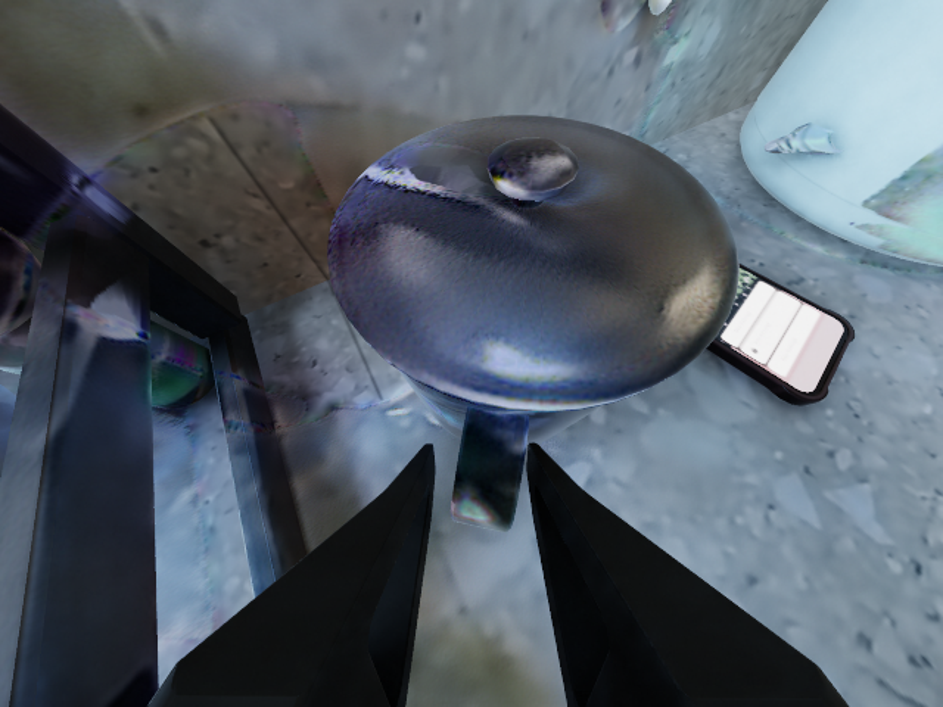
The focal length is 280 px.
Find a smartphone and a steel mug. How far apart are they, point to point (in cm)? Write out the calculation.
Smartphone: at (803, 361), depth ≈ 18.3 cm
Steel mug: at (485, 461), depth ≈ 7.4 cm
Offset across the image ≈ 21.7 cm
Depth offset = 18.3 - 7.4 = 10.9 cm
Total distance = √(offset across the image² + depth offset²) = √(21.7² + 10.9²) = 24.3 cm
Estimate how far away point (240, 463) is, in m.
0.148
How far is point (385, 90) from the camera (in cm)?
15.4
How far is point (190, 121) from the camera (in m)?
0.128
